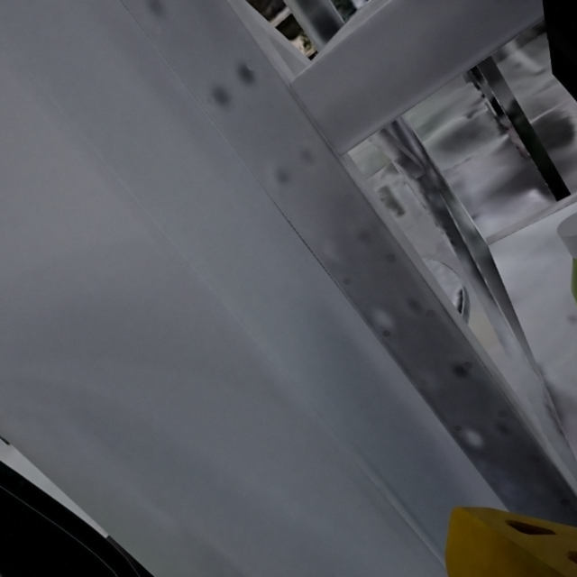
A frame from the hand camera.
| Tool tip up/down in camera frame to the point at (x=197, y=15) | up |
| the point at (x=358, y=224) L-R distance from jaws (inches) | right by 3.6 |
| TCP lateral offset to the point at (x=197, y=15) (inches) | left by 0.4 |
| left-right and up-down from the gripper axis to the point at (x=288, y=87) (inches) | right by 1.7; up by 3.8 |
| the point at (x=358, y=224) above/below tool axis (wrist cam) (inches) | up by 0.7 |
